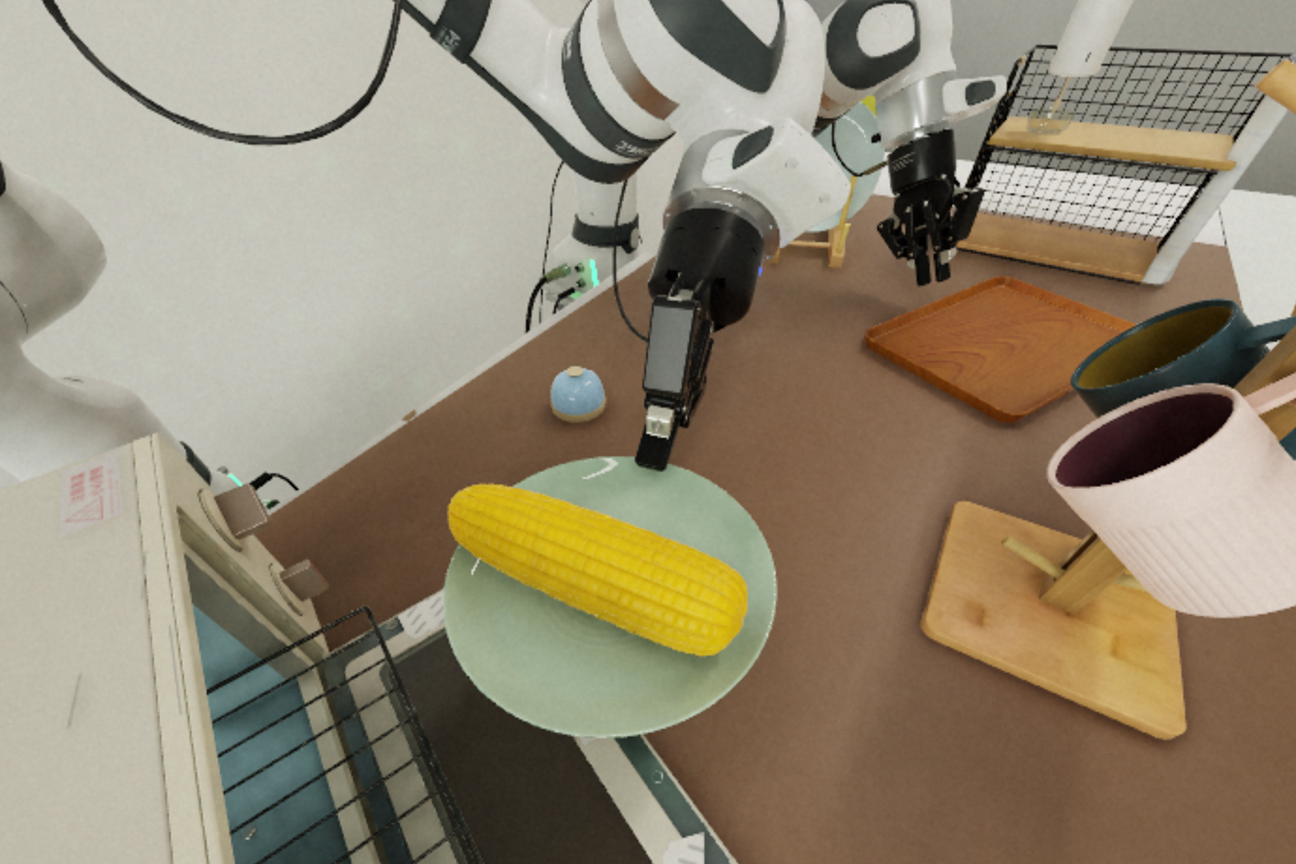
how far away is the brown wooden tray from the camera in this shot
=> 25 inches.
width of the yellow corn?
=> 2 inches.
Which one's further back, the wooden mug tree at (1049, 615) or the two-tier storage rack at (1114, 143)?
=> The two-tier storage rack.
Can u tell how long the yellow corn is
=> 7 inches.
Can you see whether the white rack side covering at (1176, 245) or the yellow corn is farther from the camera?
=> The white rack side covering.
